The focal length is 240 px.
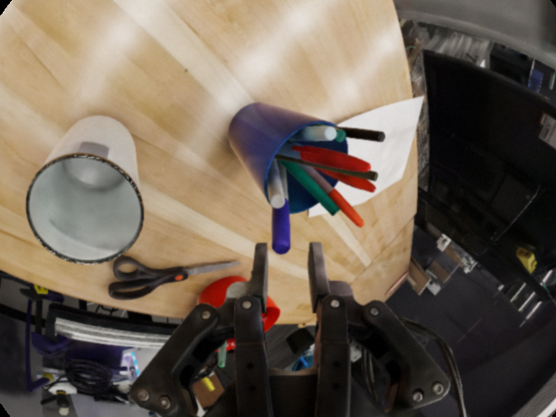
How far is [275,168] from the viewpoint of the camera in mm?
182

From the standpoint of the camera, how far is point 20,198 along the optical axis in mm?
125

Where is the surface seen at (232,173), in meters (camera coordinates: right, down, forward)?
(-0.051, -0.039, 0.258)

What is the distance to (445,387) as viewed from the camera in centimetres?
5.9

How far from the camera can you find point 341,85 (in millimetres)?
260

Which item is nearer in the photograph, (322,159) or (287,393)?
(287,393)

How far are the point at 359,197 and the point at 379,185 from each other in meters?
0.064

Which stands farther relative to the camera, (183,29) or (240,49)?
(240,49)

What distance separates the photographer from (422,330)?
0.170 metres

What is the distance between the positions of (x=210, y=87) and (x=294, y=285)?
0.458 metres

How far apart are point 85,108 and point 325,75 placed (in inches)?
9.72

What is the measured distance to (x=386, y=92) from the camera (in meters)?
0.310

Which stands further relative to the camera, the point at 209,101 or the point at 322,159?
the point at 209,101

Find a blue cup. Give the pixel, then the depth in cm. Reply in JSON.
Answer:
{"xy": [269, 125], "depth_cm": 16.7}

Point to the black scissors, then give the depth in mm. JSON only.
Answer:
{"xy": [149, 274], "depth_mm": 258}

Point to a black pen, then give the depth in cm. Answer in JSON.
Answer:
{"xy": [350, 130], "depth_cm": 13.8}

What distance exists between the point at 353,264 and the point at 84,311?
27.49 inches

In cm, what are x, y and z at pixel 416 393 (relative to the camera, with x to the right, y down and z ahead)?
(5.4, 7.3, 6.1)

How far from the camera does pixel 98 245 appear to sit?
0.418 feet

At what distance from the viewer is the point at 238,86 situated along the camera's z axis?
19.9 cm
